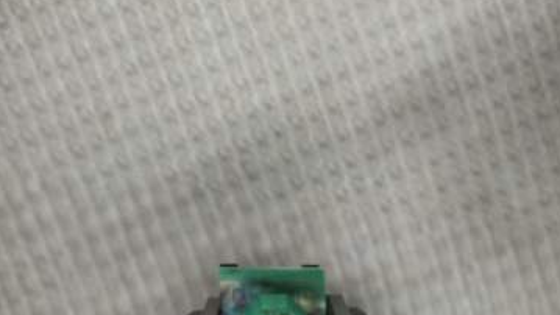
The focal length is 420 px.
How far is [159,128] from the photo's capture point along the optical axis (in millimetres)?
174

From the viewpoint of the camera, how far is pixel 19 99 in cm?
17.1

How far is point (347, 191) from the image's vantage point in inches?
6.88

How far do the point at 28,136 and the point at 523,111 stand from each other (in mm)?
203

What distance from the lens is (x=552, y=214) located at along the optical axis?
0.180 m

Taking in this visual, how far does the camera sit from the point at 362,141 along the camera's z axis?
0.575 feet

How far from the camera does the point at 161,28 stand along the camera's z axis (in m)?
0.174

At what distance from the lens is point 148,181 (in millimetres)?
173

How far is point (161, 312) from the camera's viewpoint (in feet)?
0.565

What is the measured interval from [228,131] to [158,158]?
0.102 ft

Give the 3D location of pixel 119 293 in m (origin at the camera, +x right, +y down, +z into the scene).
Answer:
(-0.068, 0.058, 0.172)

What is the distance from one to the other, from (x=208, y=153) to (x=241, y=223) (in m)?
0.032

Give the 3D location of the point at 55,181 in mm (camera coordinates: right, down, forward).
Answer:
(-93, 10, 171)

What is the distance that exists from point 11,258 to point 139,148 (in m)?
0.070

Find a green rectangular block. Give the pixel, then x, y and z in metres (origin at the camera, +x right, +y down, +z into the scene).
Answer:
(265, 307), at (-0.004, 0.047, 0.126)
